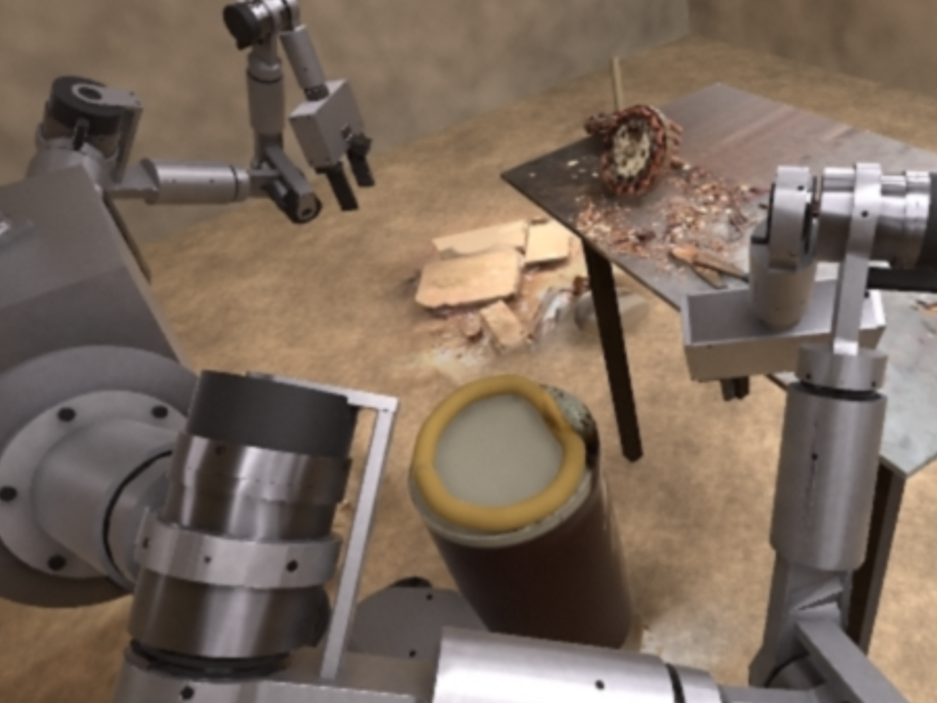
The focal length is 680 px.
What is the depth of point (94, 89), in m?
0.83
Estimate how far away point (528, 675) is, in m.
0.31
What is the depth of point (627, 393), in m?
1.72
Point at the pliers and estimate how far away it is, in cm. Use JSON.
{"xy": [704, 261], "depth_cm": 98.9}
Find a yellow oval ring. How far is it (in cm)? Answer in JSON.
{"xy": [474, 513], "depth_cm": 109.2}
